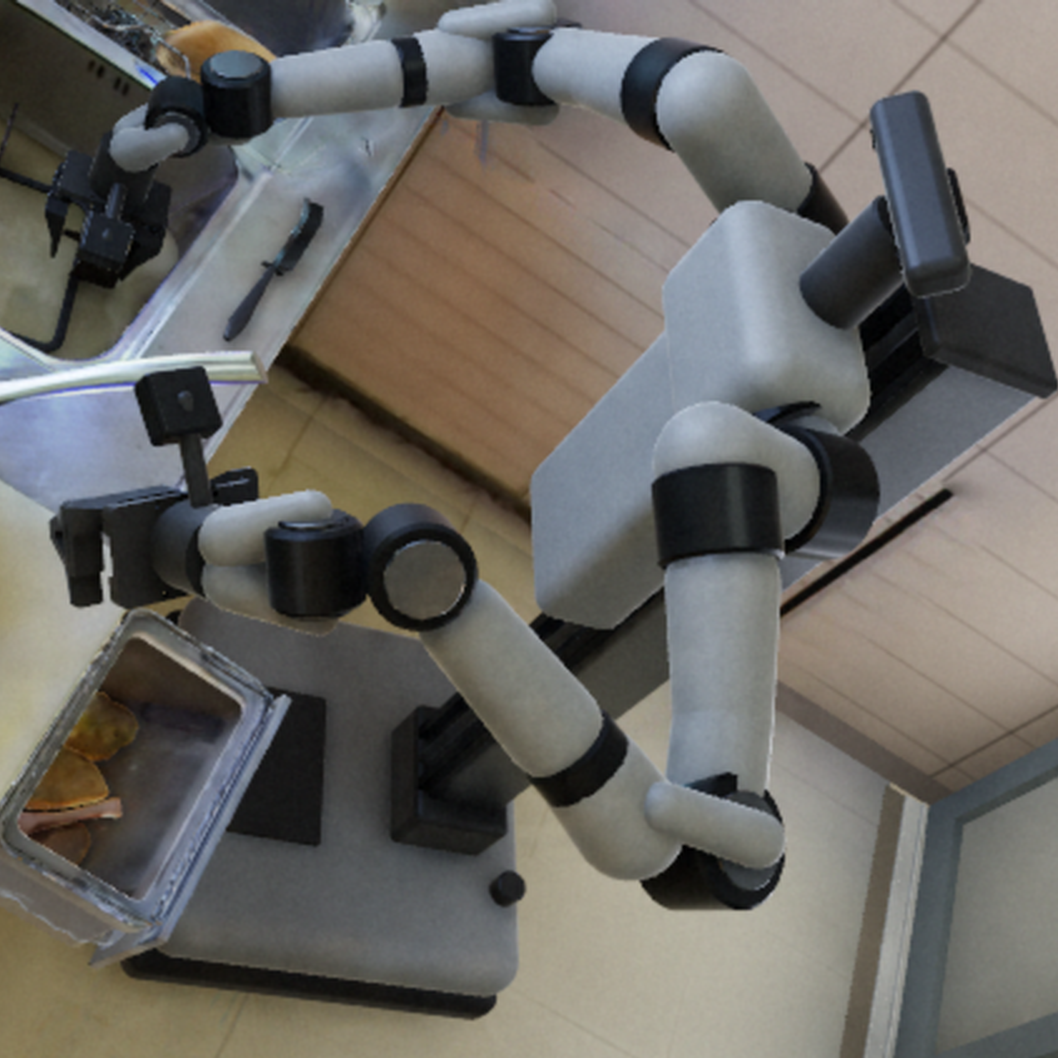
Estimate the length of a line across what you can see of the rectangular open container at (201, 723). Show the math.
Physical span ≈ 26.9 cm
Opposite edges: (45, 932), (221, 657)
Span in the image = √((221 − 45)² + (932 − 657)²) = 326 px
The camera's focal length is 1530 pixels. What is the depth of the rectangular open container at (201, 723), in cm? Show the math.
Depth = focal length × physical span / span in the image = 1530 × 26.9 / 326 = 126.2 cm
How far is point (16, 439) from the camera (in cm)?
124.7
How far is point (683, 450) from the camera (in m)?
1.040
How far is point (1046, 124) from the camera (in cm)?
172.7
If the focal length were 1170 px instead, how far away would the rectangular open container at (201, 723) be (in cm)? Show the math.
Depth = focal length × physical span / span in the image = 1170 × 26.9 / 326 = 96.5 cm
